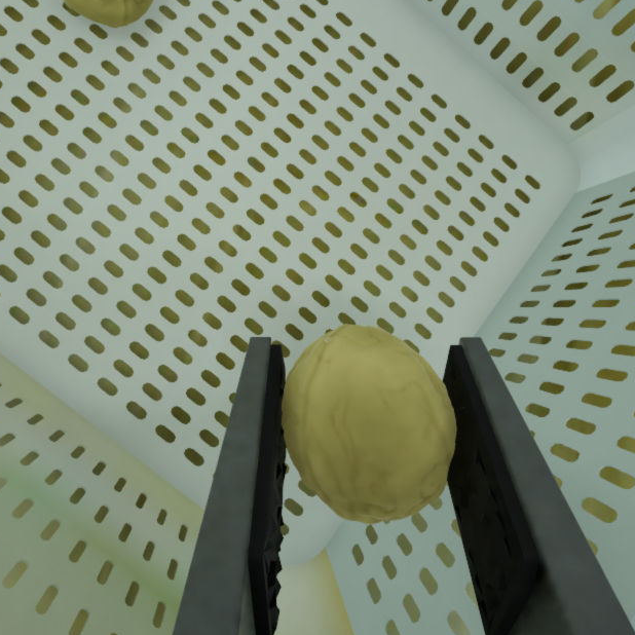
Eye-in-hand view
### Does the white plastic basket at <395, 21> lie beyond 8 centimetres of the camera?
yes

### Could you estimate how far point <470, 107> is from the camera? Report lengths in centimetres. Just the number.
20.6

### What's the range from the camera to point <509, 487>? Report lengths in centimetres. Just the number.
7.4

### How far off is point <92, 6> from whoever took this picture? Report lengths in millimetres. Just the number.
164

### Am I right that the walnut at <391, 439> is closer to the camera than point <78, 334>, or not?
yes

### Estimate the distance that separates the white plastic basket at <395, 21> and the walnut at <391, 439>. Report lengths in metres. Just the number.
0.185

